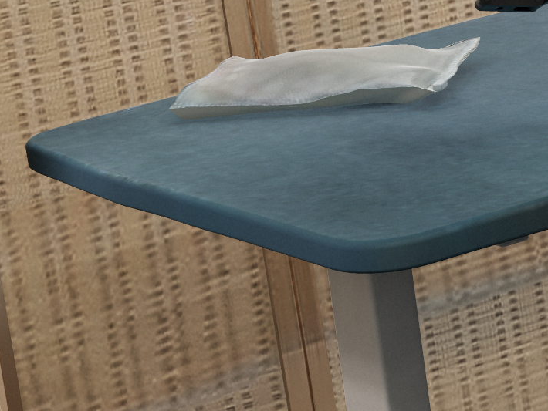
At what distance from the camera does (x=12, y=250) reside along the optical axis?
3518 millimetres

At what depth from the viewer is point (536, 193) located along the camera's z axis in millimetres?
2592

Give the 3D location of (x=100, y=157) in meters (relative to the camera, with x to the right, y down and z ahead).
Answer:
(-0.168, -0.046, 2.950)

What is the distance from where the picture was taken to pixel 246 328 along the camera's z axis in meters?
3.66

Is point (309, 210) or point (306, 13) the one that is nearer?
point (309, 210)

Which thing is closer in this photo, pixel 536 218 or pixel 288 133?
pixel 536 218

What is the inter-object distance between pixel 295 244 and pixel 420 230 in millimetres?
122

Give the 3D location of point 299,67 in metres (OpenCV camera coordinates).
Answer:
(0.025, -0.138, 3.049)

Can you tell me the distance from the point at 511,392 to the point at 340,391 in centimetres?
25.1

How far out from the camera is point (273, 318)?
12.040 ft

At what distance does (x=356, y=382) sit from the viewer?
293.3 cm

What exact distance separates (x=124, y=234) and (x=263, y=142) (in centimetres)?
68.1

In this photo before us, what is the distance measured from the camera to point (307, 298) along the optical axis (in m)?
3.68

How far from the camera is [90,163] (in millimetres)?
2934

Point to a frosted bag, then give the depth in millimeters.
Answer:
(351, 75), 3014 millimeters

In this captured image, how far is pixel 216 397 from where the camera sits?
11.998 feet

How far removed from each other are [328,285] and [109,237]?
0.29m

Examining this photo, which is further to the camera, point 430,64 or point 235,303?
point 235,303
